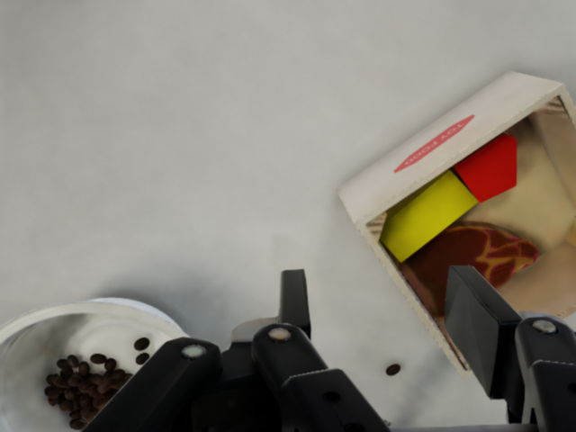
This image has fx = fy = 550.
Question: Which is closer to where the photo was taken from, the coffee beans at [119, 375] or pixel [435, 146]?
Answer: pixel [435, 146]

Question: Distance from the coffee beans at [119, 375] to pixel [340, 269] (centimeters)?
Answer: around 17.2 centimeters

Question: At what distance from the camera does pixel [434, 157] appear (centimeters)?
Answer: around 31.0 centimeters

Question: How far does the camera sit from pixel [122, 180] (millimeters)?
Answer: around 350 millimeters

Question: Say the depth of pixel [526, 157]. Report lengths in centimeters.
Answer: around 36.2 centimeters

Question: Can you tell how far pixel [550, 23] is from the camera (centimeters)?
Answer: around 33.8 centimeters

